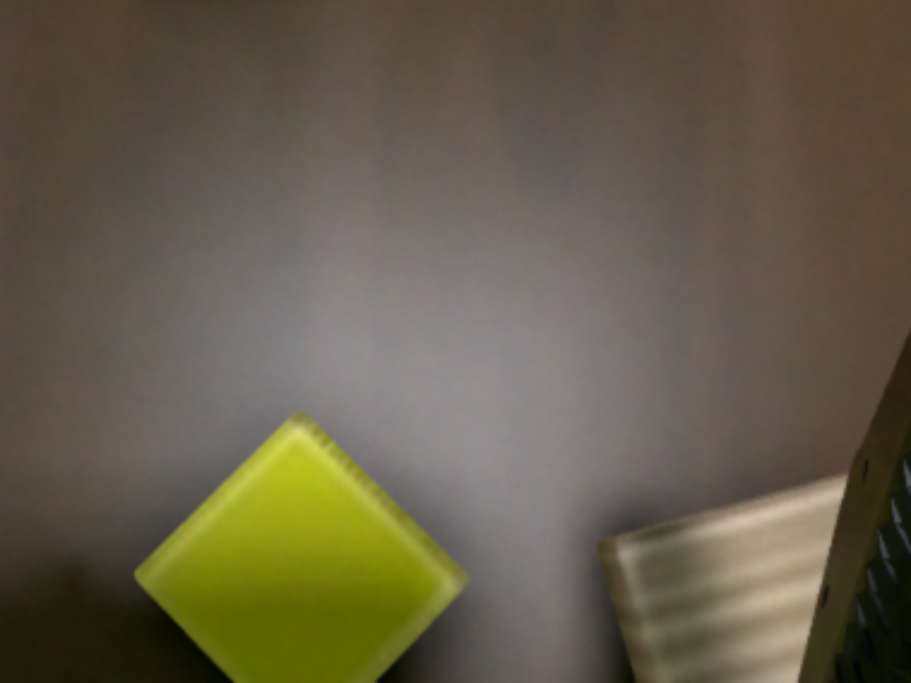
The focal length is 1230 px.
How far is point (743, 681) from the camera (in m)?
0.150
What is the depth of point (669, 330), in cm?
17.3
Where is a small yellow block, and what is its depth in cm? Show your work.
Position in the image: (328, 571)
Edge pixels: (213, 493), (388, 668)
Size in pixels = sqrt((388 - 213)^2 + (668 - 493)^2) = 247 px
Actual size ≈ 3.1 cm
Depth = focal length * actual size / size in pixels = 1230 * 3.1 / 247 = 15.4 cm
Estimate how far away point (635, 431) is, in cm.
17.1
